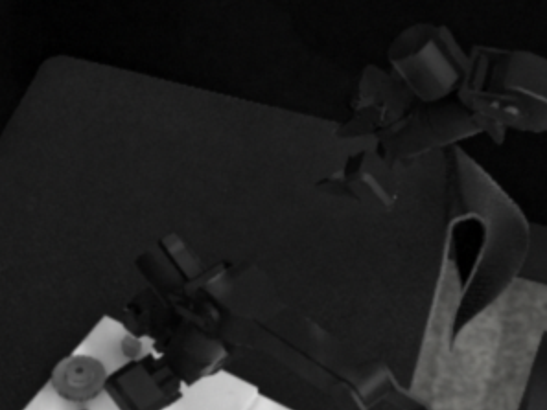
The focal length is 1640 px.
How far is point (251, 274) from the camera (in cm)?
164.2
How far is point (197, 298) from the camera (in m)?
1.652
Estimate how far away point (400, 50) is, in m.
1.688
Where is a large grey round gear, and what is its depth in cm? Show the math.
Pixel: (72, 370)
Edges: (79, 354), (79, 402)
Size in the image = 402 - 354 = 48 px
True size ≈ 5.8 cm
Depth = focal length * true size / size in the image = 1640 * 5.8 / 48 = 198.2 cm
